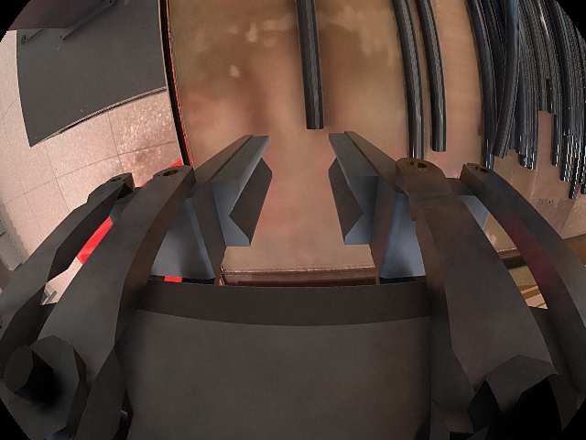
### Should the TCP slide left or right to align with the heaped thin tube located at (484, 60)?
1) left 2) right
2

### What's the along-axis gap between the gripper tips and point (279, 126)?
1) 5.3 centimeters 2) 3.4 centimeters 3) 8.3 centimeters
2

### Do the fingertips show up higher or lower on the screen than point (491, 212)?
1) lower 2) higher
2

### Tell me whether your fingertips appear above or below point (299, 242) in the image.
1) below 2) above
2

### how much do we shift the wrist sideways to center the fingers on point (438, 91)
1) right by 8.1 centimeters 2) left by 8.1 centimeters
1

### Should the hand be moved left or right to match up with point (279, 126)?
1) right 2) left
2

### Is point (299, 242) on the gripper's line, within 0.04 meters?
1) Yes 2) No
2

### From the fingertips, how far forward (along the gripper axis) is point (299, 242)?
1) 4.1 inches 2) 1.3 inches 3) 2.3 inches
2

